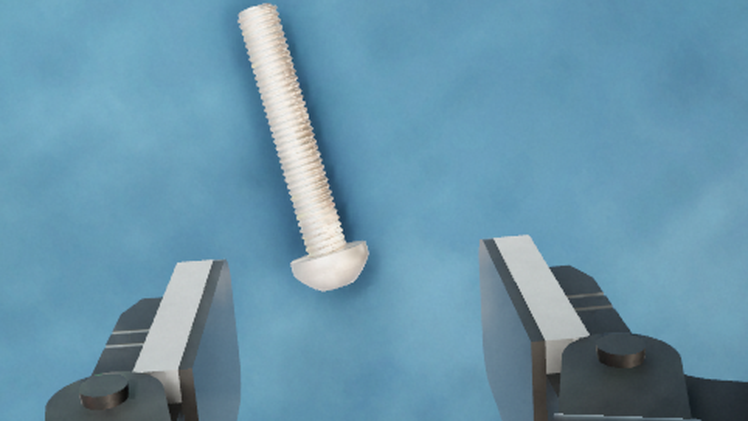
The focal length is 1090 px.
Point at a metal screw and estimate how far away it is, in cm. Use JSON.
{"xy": [284, 117], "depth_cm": 20.1}
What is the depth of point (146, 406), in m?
0.109
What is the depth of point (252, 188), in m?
0.211
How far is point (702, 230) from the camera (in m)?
0.219
